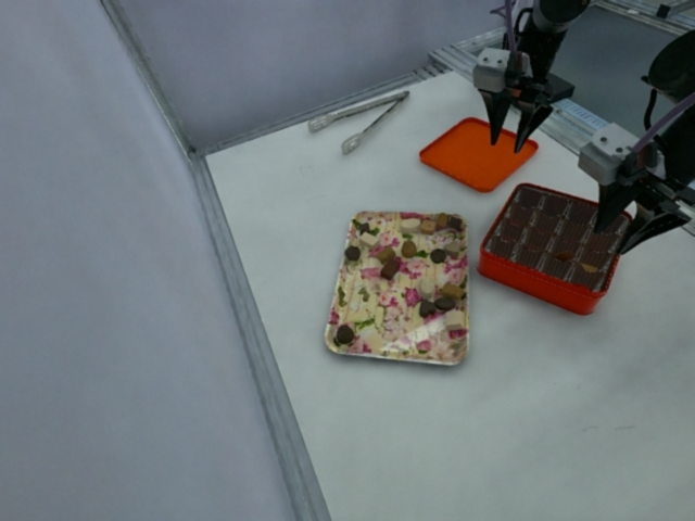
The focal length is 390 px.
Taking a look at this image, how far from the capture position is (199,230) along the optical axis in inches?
29.34

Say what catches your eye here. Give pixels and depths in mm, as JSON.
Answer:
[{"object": "red chocolate box", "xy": [540, 291], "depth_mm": 606}, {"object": "flower patterned tray", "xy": [387, 327], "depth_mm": 621}]

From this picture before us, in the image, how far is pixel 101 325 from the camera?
0.786ft

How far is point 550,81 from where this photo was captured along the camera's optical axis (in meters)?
0.945

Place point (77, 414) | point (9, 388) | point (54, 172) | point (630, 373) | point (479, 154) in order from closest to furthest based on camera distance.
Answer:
point (9, 388)
point (77, 414)
point (54, 172)
point (630, 373)
point (479, 154)

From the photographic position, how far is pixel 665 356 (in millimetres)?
541

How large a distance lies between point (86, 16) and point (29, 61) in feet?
1.235

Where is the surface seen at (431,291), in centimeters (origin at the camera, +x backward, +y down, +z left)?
(-63.6, 5.0, -13.6)

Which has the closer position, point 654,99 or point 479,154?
point 654,99

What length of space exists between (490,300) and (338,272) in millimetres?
259

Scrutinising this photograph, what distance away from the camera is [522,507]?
0.458m

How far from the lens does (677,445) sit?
1.559ft

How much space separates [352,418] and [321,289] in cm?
22.6

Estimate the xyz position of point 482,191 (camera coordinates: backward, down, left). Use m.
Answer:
(-0.775, -0.135, -0.266)

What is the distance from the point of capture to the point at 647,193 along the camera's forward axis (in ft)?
1.334

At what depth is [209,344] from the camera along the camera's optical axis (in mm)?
462

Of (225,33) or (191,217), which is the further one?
(225,33)

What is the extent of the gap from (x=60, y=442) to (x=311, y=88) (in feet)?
3.559
